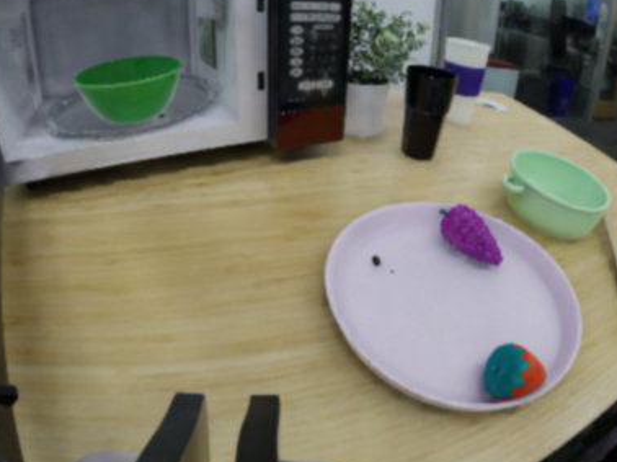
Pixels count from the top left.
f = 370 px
Ignoring sideways offset, the purple toy at (462, 234) is ahead of the fingertips along the gripper's axis by 9.7 in.
The light green bowl at (557, 208) is located 17.0 in from the end effector's fingertips.
Lining my fingers up with the red toy strawberry at (506, 373) takes a sideways move of 6.7 in to the right.
The lateral move that lines the hand up with the spot at (575, 286) is 13.2 in to the right.
To line the gripper up with the green bowl at (134, 90), it needs to move 6.1 in to the left.
In its own frame, the gripper should go toward the purple toy at (462, 234) by 7.8 in to the right and 1.7 in up.
